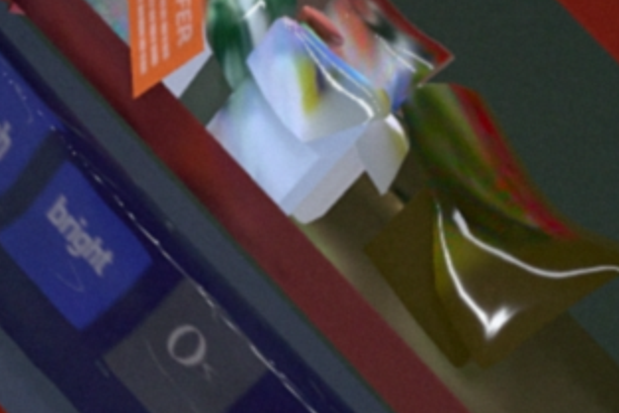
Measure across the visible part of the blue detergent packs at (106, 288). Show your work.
True size ≈ 20.0 cm
Edges: (29, 359), (176, 225)
Size in the image = sqrt((176 - 29)^2 + (359 - 225)^2) = 199 px
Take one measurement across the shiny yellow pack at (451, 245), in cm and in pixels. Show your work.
True size ≈ 20.2 cm
Edges: (397, 298), (529, 172)
Size in the image = sqrt((529 - 397)^2 + (298 - 172)^2) = 182 px
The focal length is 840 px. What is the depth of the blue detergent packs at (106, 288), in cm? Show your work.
Distance = focal length * true size / size in the image = 840 * 20.0 / 199 = 84.4 cm
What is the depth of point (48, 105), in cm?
87.1
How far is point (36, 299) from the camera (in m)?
0.84
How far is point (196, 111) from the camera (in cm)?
75.0
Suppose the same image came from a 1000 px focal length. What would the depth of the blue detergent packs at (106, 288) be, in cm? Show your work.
Distance = focal length * true size / size in the image = 1000 * 20.0 / 199 = 100.5 cm
